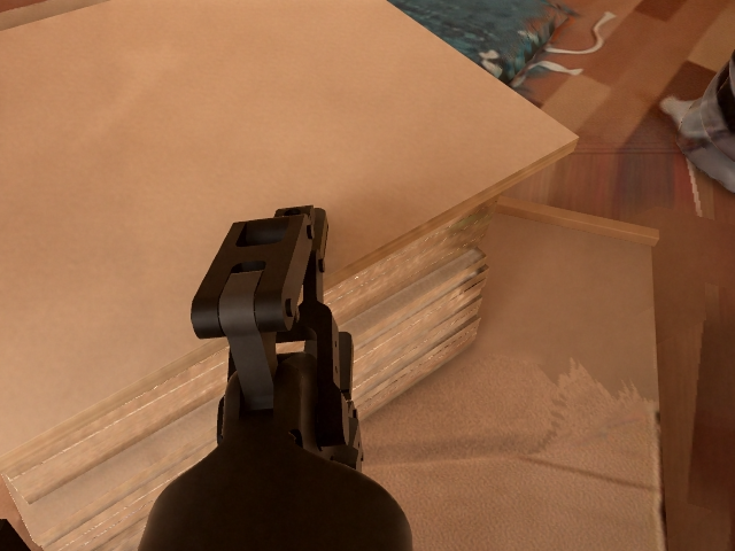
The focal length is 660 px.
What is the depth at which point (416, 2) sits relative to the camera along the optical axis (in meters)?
0.98

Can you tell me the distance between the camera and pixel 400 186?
31.6cm

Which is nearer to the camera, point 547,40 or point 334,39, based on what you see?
point 334,39

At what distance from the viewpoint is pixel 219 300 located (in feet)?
0.56

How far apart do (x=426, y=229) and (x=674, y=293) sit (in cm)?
54.3

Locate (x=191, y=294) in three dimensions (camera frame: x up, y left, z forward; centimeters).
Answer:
(-0.8, 7.1, 26.7)

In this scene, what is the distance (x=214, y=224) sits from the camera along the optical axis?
29.2cm

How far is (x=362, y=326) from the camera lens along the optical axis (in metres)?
0.41

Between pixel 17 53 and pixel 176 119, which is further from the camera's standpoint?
pixel 17 53

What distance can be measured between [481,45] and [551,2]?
0.27 metres

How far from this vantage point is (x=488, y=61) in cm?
93.1

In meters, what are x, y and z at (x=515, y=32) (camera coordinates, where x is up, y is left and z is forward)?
(0.361, -0.220, 0.980)

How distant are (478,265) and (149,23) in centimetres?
26.0

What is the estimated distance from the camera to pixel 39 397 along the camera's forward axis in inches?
9.21

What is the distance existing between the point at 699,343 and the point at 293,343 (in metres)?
0.51

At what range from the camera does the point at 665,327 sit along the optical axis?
71.3 centimetres

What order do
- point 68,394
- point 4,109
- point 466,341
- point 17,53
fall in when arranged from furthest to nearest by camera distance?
point 466,341, point 17,53, point 4,109, point 68,394
